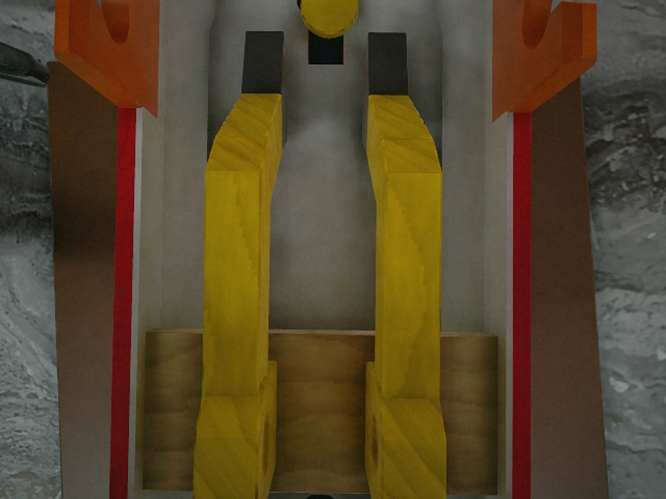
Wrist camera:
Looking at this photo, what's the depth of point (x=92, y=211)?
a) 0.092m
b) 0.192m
b
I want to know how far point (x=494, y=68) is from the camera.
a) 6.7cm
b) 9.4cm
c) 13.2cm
b
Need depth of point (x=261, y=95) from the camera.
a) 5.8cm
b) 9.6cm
b
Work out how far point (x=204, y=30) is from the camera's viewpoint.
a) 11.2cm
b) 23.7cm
a
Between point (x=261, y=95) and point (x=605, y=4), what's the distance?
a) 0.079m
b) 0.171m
b
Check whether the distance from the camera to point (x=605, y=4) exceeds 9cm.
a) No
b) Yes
b
